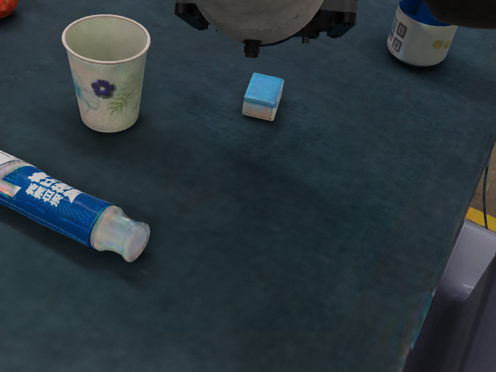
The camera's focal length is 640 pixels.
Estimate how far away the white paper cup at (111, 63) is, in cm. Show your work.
Actual size: about 10.1 cm
Endpoints: (99, 14), (128, 127)
Apparent size = sqrt((128 - 99)^2 + (127 - 14)^2) = 117 px
Distance from the camera = focal length * actual size / apparent size = 640 * 10.1 / 117 = 55.2 cm
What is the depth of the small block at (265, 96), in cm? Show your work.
Actual size: about 3.3 cm
Endpoints: (245, 92), (279, 100)
Apparent size = sqrt((279 - 245)^2 + (100 - 92)^2) = 35 px
Distance from the camera = focal length * actual size / apparent size = 640 * 3.3 / 35 = 60.3 cm
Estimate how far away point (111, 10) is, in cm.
72.7
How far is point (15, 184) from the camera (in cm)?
48.7
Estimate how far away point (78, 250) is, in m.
0.490
